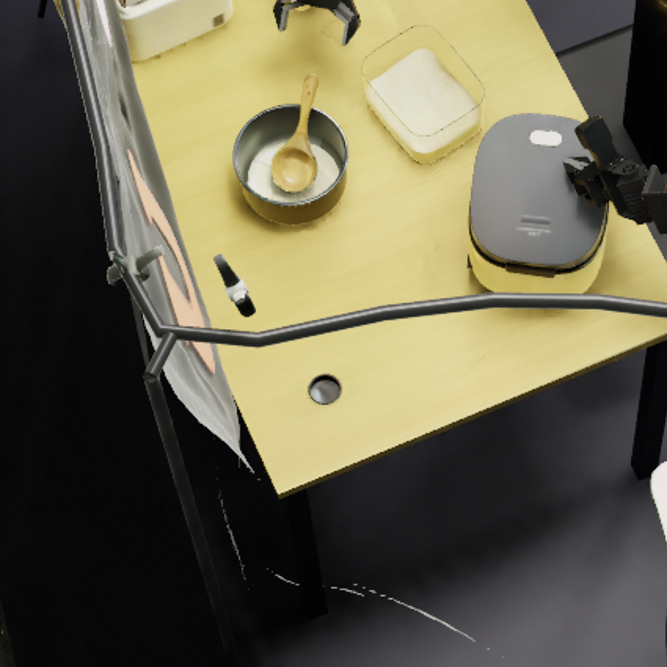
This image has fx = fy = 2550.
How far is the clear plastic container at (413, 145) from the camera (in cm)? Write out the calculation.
True span ≈ 23.0 cm
Opposite edges: (385, 42), (462, 145)
Apparent span = √((462 - 385)² + (145 - 42)²) = 129 px
Depth = focal length · true span / apparent span = 2550 · 23.0 / 129 = 454.7 cm
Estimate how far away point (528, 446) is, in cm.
515.1
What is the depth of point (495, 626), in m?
4.986
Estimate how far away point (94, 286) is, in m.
5.301
